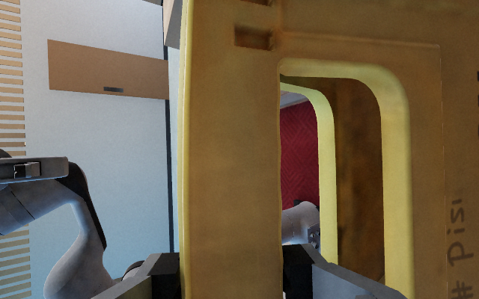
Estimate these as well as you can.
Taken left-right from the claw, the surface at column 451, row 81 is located 4.5 inches right.
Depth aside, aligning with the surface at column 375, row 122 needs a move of 6.1 inches right and 3.2 inches up.
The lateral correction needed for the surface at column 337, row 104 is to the right.
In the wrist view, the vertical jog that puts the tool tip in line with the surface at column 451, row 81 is 3.4 inches up.
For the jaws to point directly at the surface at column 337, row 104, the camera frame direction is up.
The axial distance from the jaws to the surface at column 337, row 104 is 2.3 inches.
